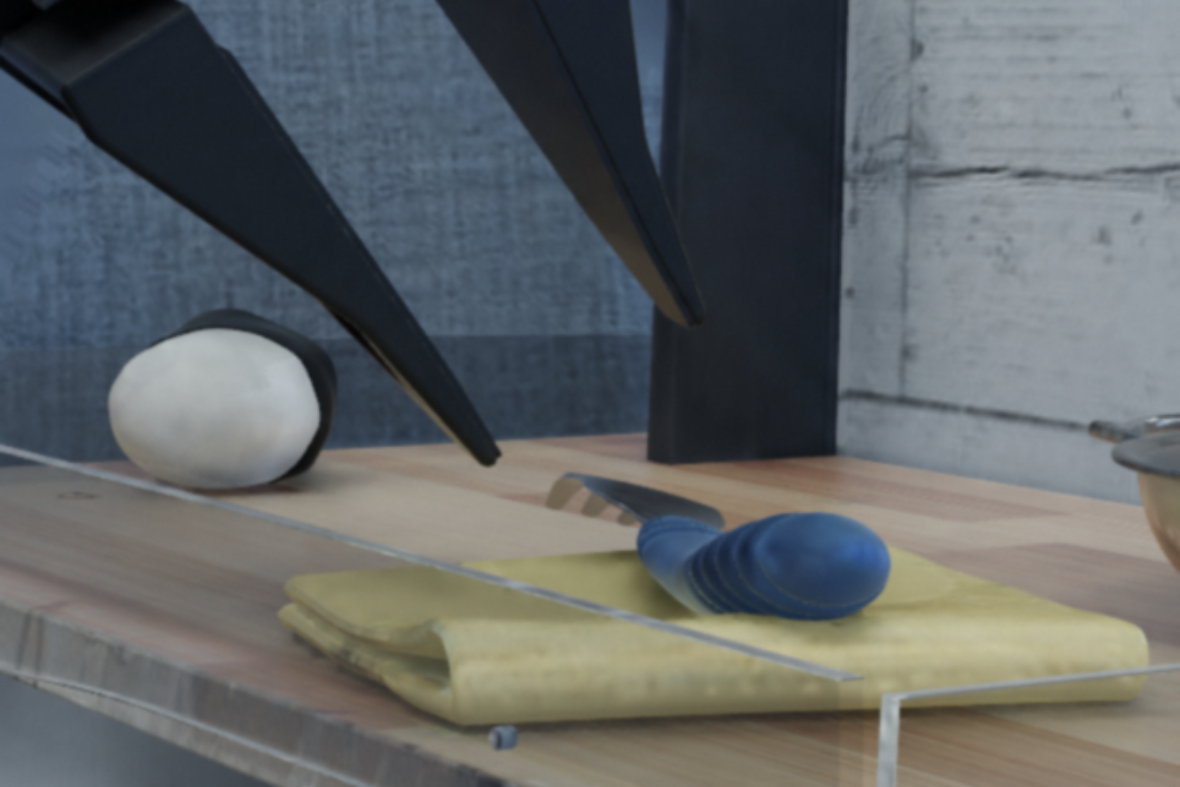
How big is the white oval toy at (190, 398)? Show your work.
True span ≈ 4.9 cm
Opposite edges: (109, 398), (336, 398)
Span in pixels = 336 - 109 = 227 px
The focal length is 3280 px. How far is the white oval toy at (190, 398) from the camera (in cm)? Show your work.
Depth = focal length * true span / span in pixels = 3280 * 4.9 / 227 = 70.8 cm
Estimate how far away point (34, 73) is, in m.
0.45
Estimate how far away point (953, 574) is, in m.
0.50
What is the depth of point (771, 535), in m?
0.42
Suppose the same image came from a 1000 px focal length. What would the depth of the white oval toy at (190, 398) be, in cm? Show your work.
Depth = focal length * true span / span in pixels = 1000 * 4.9 / 227 = 21.6 cm
